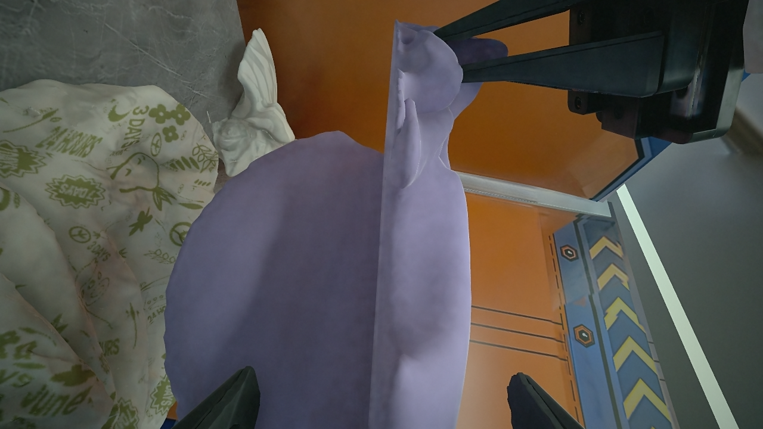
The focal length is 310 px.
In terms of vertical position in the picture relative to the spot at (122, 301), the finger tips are further down.
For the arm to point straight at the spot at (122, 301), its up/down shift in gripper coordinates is 78 mm down.
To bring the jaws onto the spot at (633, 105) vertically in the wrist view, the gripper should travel 78 mm up.
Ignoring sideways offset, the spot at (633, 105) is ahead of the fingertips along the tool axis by 79 mm.
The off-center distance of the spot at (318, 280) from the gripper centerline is 34 mm left.
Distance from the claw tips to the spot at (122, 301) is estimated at 265 mm.
